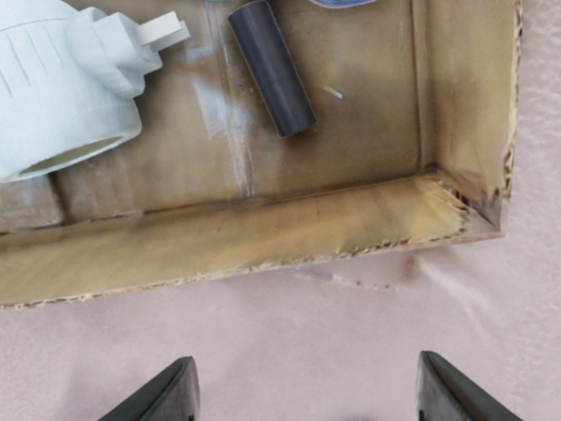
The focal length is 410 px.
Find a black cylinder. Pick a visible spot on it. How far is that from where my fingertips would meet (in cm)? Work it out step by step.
Where the fingertips would meet: pixel (305, 379), depth: about 9.3 cm
Black cylinder: pixel (280, 66), depth: about 16.1 cm
Ahead = object depth - fingertip depth = 16.1 - 9.3 = 6.8 cm
Right of the fingertips: about -1.3 cm
Down from the fingertips: about -9.6 cm
Straight-line distance = sqrt(ahead^2 + right^2 + down^2) = sqrt(6.8^2 + (-1.3)^2 + (-9.6)^2) = 11.8 cm
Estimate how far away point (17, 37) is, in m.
0.13
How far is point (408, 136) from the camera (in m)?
0.19
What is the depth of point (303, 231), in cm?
15.4
